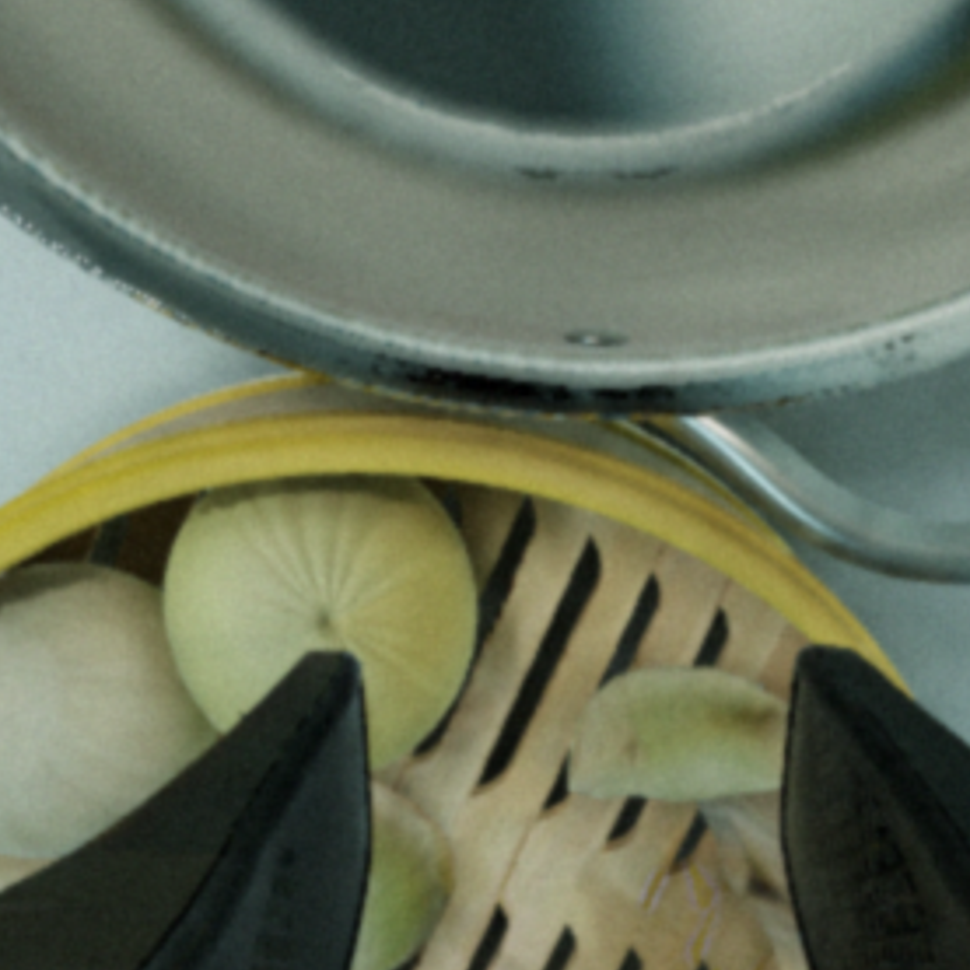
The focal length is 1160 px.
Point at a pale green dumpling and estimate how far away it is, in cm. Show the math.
Location: (705, 733)
Endpoints: (677, 666), (677, 801)
Apparent span = 801 - 666 = 135 px
Real span: about 2.6 cm
Distance from the camera = focal length * real span / apparent span = 1160 * 2.6 / 135 = 22.3 cm
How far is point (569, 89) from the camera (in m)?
0.22
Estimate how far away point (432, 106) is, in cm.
22.3
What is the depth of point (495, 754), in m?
0.25
